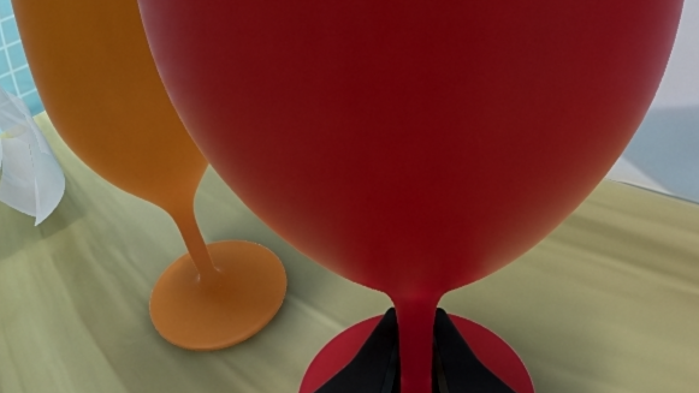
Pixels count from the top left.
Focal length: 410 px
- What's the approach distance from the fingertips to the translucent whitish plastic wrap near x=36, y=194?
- 12.8 centimetres more.
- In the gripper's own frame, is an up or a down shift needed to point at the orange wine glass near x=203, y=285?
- You'd move down.
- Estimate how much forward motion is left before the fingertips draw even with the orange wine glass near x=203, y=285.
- It's 5.5 centimetres.
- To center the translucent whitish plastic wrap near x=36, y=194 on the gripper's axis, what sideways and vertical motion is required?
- It's 31.6 centimetres to the left and 3.3 centimetres down in the gripper's frame.
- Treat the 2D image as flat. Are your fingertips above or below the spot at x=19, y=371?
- The fingertips appear above the spot at x=19, y=371 in the 2D image.
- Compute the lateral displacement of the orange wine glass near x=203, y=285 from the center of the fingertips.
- It's 10.2 centimetres to the left.
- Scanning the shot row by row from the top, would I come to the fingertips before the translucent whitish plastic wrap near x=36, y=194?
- No.
